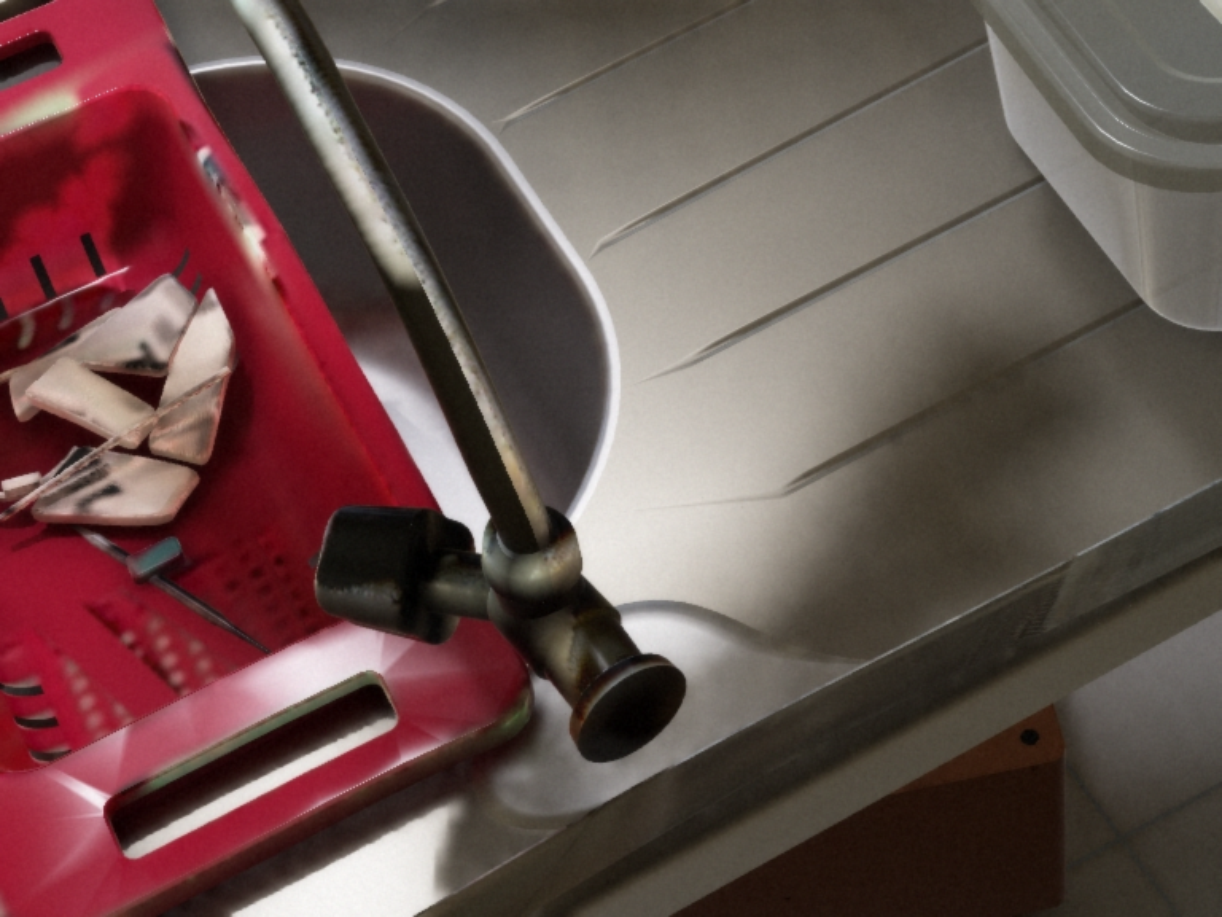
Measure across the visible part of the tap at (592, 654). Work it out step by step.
Physical span ≈ 7.8 cm
Endpoints: (482, 550), (666, 724)
Apparent span = √((666 − 482)² + (724 − 550)²) = 253 px
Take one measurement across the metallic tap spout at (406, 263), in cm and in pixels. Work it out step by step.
Physical span ≈ 1.6 cm
Endpoints: (380, 277), (432, 250)
Apparent span = √((432 − 380)² + (277 − 250)²) = 59 px
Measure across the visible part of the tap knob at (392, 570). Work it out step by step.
Physical span ≈ 4.0 cm
Endpoints: (379, 631), (407, 506)
Apparent span = √((407 − 379)² + (631 − 506)²) = 128 px
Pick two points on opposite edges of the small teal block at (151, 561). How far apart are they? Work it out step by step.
Physical span ≈ 2.2 cm
Endpoints: (129, 572), (181, 549)
Apparent span = √((181 − 129)² + (572 − 549)²) = 57 px
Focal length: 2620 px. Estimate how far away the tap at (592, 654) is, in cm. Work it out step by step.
Depth = focal length × physical span / apparent span = 2620 × 7.8 / 253 = 80.8 cm
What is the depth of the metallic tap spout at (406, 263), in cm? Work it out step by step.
Depth = focal length × physical span / apparent span = 2620 × 1.6 / 59 = 71.1 cm
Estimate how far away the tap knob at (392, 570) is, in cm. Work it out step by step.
Depth = focal length × physical span / apparent span = 2620 × 4.0 / 128 = 81.9 cm
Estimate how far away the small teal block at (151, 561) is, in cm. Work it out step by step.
Depth = focal length × physical span / apparent span = 2620 × 2.2 / 57 = 101.1 cm
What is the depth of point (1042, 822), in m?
1.743
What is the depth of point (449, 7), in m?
1.123
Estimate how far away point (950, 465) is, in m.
0.943
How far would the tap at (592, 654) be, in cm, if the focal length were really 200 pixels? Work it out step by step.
Depth = focal length × physical span / apparent span = 200 × 7.8 / 253 = 6.2 cm
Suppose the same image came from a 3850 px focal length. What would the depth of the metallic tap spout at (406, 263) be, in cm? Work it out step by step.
Depth = focal length × physical span / apparent span = 3850 × 1.6 / 59 = 104.4 cm
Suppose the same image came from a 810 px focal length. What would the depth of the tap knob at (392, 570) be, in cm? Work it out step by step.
Depth = focal length × physical span / apparent span = 810 × 4.0 / 128 = 25.3 cm
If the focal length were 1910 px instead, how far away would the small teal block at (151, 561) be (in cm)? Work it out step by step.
Depth = focal length × physical span / apparent span = 1910 × 2.2 / 57 = 73.7 cm
